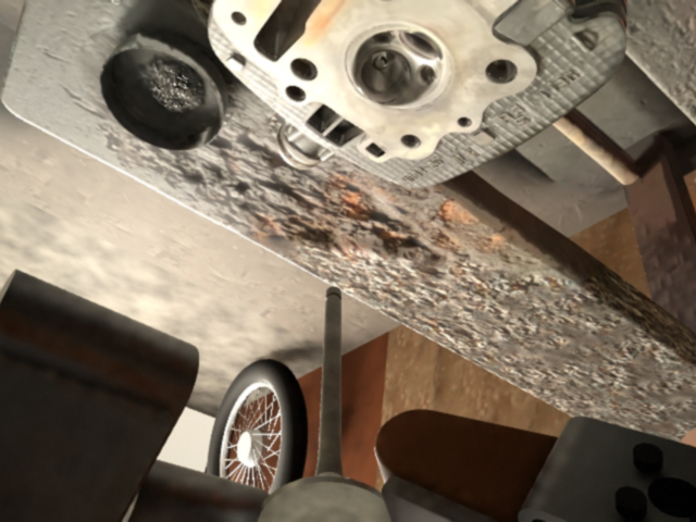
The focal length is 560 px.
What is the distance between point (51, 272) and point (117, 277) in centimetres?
22.6

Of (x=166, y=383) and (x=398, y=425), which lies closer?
(x=166, y=383)

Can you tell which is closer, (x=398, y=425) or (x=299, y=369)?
(x=398, y=425)

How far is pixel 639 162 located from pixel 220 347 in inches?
57.57

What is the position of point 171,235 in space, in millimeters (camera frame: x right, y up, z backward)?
(-487, 70, -1516)

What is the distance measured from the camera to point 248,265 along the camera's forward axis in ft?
5.198

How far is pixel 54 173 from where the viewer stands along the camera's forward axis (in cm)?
137.4

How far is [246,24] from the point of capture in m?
0.282

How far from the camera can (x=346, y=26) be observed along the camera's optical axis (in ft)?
0.885

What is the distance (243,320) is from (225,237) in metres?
0.423

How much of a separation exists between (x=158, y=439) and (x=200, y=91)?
1.143 ft

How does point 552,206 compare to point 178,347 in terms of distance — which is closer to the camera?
point 178,347

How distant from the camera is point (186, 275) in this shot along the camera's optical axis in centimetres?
166.2

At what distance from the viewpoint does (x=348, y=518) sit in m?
0.105

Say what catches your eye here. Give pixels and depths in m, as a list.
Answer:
- engine valve (347, 494): 0.100 m

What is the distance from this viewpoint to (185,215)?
1.443 m

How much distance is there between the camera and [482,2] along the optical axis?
243 mm

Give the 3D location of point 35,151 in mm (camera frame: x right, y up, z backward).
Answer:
(-757, 264, -1321)
